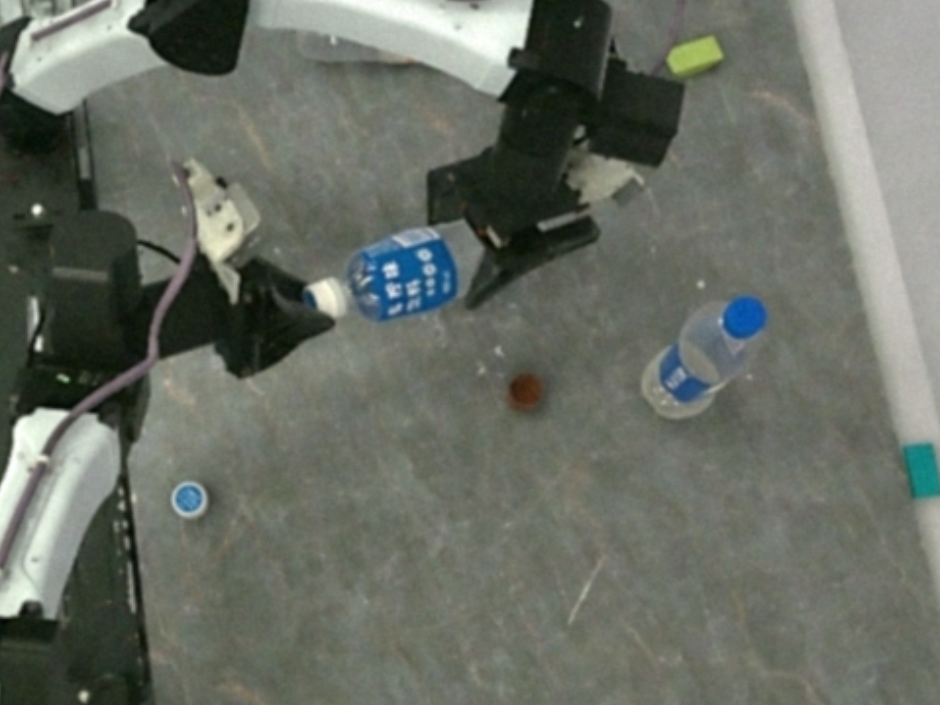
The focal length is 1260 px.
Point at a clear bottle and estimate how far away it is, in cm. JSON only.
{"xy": [424, 260], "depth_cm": 99.7}
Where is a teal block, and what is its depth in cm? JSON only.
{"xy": [919, 460], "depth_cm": 114.8}
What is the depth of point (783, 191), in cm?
120.9
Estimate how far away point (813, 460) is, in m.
1.151
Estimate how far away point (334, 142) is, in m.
1.205
